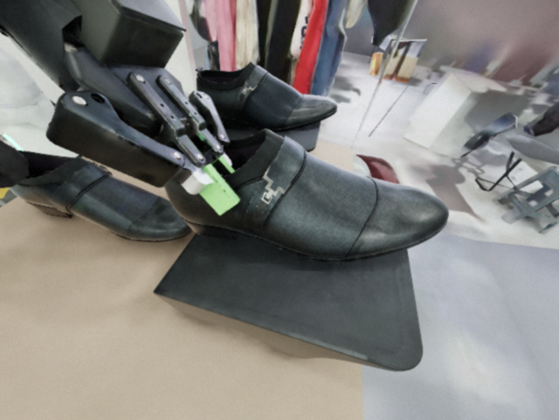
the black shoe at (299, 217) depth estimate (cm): 16.9
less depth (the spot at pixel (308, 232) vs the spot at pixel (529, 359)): spot at pixel (308, 232)
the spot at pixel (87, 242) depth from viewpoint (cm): 30.7
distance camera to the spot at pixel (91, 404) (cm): 19.7
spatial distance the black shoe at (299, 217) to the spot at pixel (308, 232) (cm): 1.6
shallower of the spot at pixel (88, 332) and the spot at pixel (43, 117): spot at pixel (88, 332)
